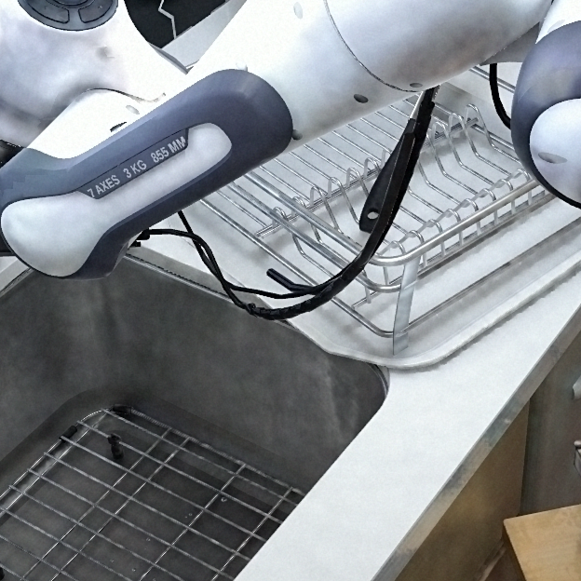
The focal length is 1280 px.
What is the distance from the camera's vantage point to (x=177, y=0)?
157.4 centimetres

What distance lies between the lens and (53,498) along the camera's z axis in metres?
1.356

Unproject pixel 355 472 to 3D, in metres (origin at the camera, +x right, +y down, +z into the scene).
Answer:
(0.053, 0.149, 1.042)

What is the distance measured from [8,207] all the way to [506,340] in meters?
0.504

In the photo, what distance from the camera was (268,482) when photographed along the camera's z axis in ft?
4.408

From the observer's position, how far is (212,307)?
126.6cm

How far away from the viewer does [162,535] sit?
131.0 cm

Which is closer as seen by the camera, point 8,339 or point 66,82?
point 66,82

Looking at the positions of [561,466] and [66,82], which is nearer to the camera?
[66,82]

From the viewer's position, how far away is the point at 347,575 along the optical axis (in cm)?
96.4

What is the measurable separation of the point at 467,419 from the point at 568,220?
0.284 meters

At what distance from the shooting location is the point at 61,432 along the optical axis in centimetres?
140.9

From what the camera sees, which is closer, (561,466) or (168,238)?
(168,238)

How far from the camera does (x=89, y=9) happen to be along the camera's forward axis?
842 mm

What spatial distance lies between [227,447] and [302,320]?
25.1 centimetres

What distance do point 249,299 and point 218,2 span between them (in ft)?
1.856

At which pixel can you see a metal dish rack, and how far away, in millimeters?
(408, 285), 1080 millimeters

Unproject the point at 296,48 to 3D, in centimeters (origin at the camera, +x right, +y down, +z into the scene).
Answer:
(0.3, -13.3, 70.4)
